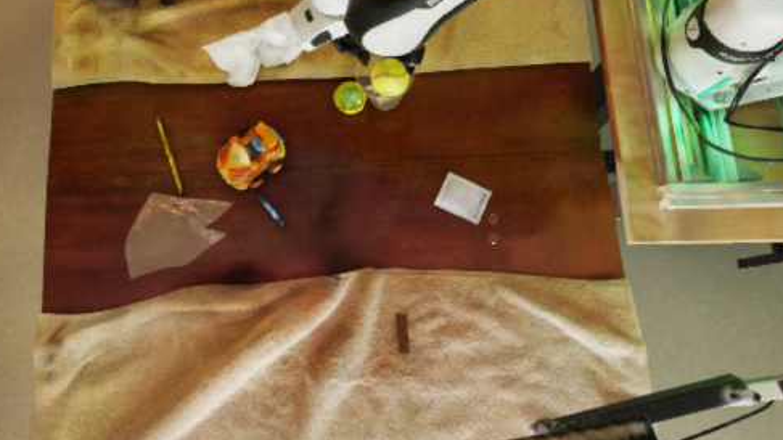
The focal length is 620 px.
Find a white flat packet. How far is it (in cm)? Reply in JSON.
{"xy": [470, 199], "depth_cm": 106.4}
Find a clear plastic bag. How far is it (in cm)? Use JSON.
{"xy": [163, 225], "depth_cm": 107.6}
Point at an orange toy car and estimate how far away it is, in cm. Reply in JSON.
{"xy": [243, 164], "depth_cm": 107.5}
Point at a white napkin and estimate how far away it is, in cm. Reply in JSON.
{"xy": [253, 48], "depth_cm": 116.1}
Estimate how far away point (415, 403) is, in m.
0.978
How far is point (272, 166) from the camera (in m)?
1.100
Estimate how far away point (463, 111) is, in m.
1.117
